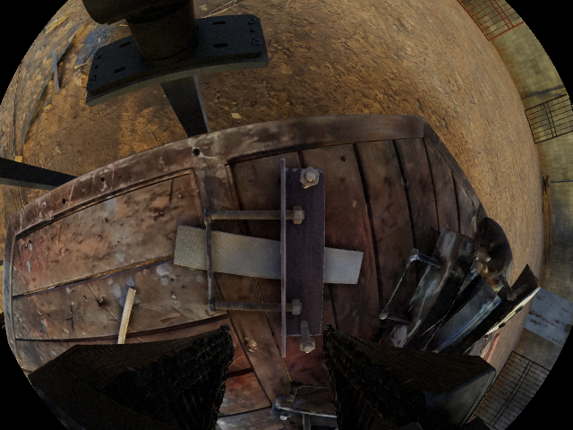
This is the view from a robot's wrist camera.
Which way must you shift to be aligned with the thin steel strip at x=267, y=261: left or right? left
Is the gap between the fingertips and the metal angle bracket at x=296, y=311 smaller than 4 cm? No
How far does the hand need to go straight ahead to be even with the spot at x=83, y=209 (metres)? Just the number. 0.058
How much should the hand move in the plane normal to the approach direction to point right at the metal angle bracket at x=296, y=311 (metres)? right 0.013, down 0.022
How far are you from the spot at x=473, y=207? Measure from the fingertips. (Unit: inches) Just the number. 17.0
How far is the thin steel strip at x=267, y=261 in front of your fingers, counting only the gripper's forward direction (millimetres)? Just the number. 100
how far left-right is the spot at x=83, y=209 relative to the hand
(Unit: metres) left 0.208
